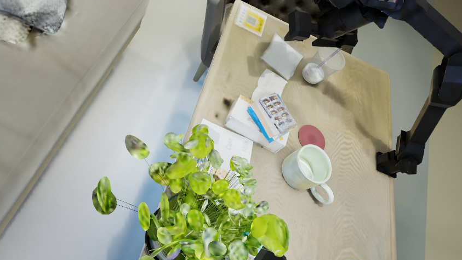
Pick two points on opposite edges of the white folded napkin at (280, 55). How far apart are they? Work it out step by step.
True size ~ 11.3 cm
Edge pixels: (268, 46), (295, 67)
Size in pixels = sqrt((295 - 268)**2 + (67 - 46)**2) = 34 px
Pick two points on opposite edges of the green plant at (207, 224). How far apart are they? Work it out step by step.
True size ~ 21.9 cm
Edge pixels: (140, 224), (286, 224)
Size in pixels = 286 - 140 = 146 px
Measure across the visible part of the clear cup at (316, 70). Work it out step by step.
True size ~ 6.9 cm
Edge pixels: (308, 62), (324, 78)
Size in pixels = sqrt((324 - 308)**2 + (78 - 62)**2) = 23 px
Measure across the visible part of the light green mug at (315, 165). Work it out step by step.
True size ~ 11.3 cm
Edge pixels: (303, 190), (324, 151)
Size in pixels = sqrt((324 - 303)**2 + (190 - 151)**2) = 44 px
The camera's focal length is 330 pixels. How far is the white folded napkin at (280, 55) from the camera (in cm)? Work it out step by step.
Distance from the camera = focal length * true size / size in pixels = 330 * 11.3 / 34 = 109.7 cm
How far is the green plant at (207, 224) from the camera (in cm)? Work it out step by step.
Distance from the camera = focal length * true size / size in pixels = 330 * 21.9 / 146 = 49.5 cm
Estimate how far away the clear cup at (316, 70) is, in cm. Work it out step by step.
Distance from the camera = focal length * true size / size in pixels = 330 * 6.9 / 23 = 99.0 cm
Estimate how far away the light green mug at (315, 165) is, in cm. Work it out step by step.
Distance from the camera = focal length * true size / size in pixels = 330 * 11.3 / 44 = 84.8 cm
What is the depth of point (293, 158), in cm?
83.6
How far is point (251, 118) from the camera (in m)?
0.859
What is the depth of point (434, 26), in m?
0.619
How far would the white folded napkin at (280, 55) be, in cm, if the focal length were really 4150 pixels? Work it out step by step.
Distance from the camera = focal length * true size / size in pixels = 4150 * 11.3 / 34 = 1379.3 cm
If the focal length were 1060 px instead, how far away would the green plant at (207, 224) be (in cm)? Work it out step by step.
Distance from the camera = focal length * true size / size in pixels = 1060 * 21.9 / 146 = 159.0 cm
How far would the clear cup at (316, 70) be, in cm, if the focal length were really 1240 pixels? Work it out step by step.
Distance from the camera = focal length * true size / size in pixels = 1240 * 6.9 / 23 = 372.0 cm
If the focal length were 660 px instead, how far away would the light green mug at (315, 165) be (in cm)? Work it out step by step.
Distance from the camera = focal length * true size / size in pixels = 660 * 11.3 / 44 = 169.5 cm
